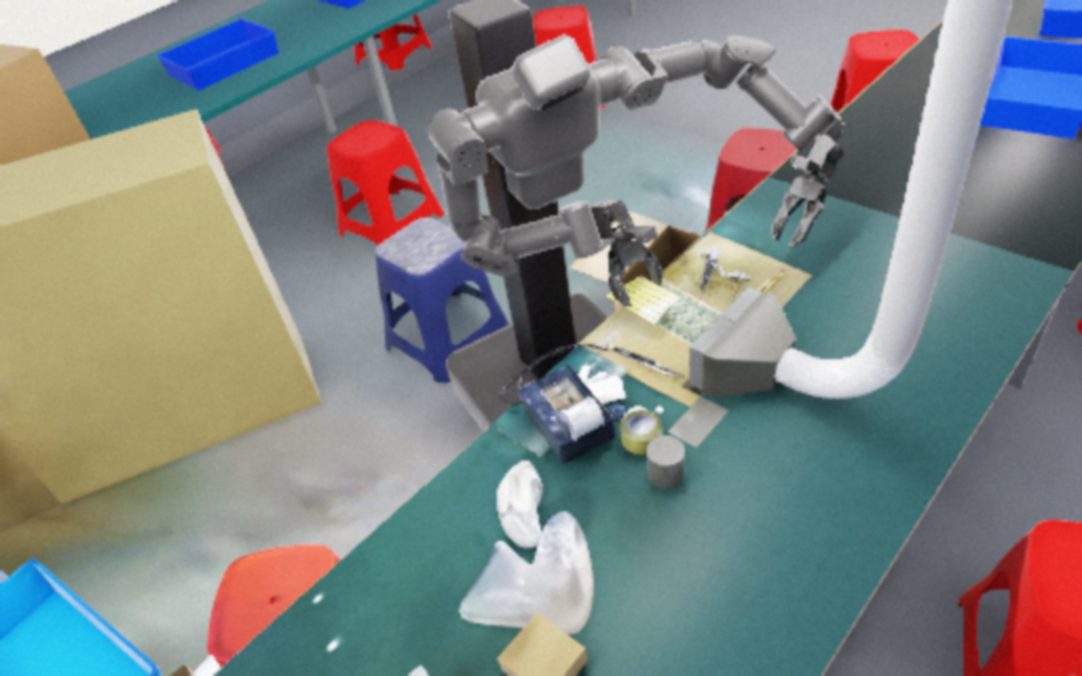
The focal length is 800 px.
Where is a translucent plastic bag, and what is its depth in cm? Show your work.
Position in the image: (563, 586)
Endpoints: (486, 564), (591, 575)
Apparent size = sqrt((591 - 486)^2 + (575 - 564)^2) = 106 px
Real size ≈ 21.0 cm
Distance from the camera = focal length * real size / apparent size = 800 * 21.0 / 106 = 158.5 cm
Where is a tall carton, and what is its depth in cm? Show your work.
Position in the image: (119, 364)
Endpoints: (59, 150), (178, 458)
Apparent size = sqrt((178 - 59)^2 + (458 - 150)^2) = 330 px
Real size ≈ 111.6 cm
Distance from the camera = focal length * real size / apparent size = 800 * 111.6 / 330 = 270.5 cm
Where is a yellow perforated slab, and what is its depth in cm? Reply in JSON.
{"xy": [645, 301], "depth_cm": 200.7}
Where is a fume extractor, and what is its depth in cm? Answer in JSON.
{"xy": [719, 358], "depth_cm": 174.7}
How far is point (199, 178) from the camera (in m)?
2.35
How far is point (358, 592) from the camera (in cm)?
158.8
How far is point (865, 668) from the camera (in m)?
2.09
